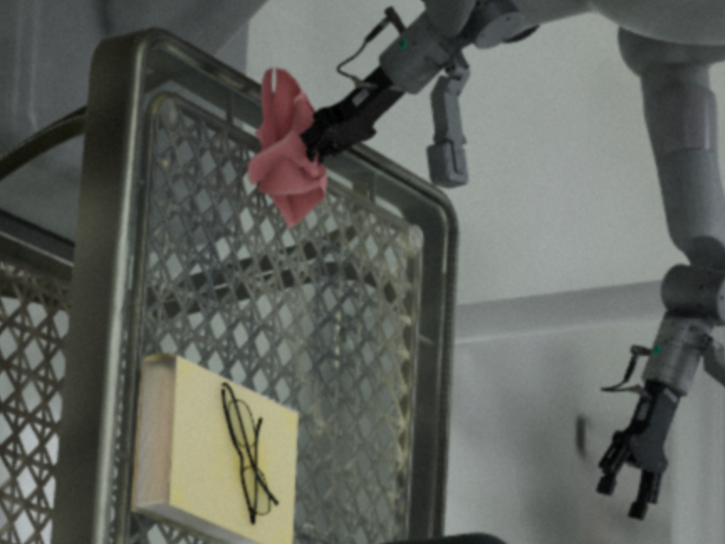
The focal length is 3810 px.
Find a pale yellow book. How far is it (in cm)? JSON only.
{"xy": [190, 457], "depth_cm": 381.1}
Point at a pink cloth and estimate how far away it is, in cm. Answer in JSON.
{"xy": [284, 187], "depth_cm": 403.9}
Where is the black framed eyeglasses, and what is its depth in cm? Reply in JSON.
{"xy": [259, 502], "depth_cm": 387.5}
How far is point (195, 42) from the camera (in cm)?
452.6
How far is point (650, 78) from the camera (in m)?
4.492
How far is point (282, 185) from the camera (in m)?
4.040
